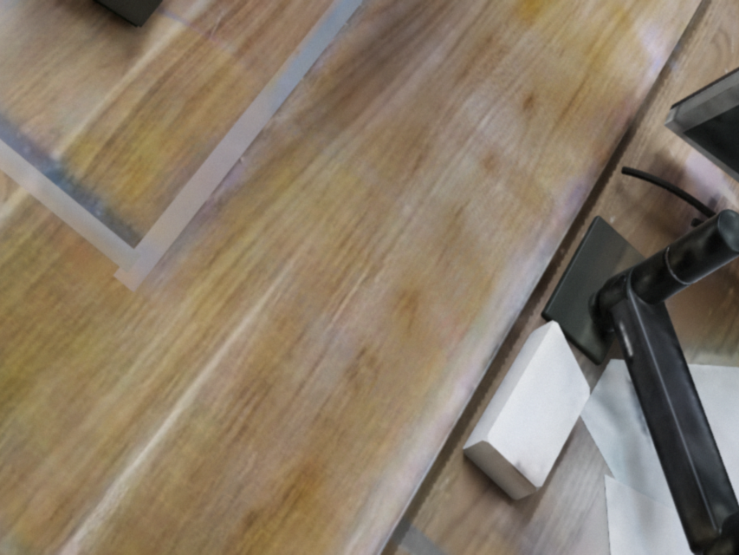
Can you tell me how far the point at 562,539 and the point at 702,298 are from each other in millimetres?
305

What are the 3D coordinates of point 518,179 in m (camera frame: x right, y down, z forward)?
(0.123, -0.081, 1.266)

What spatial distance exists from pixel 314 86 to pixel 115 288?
254mm

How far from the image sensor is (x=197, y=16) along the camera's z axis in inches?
45.48

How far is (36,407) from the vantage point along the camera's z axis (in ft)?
3.20

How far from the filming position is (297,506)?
1046 mm

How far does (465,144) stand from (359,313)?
19.8 centimetres

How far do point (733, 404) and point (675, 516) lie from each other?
0.14 metres

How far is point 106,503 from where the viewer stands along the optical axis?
97.5cm

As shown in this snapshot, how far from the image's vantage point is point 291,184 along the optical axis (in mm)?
1143

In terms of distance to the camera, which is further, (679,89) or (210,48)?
(679,89)

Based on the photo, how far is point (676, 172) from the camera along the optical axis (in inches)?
57.16

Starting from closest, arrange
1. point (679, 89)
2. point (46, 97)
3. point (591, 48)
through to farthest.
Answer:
point (46, 97)
point (591, 48)
point (679, 89)

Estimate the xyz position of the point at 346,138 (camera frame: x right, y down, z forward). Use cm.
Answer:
(-1.7, -10.8, 118.7)

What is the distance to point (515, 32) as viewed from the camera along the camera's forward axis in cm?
132.8

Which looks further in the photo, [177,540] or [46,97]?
[46,97]

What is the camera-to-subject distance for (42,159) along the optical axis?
1043 millimetres
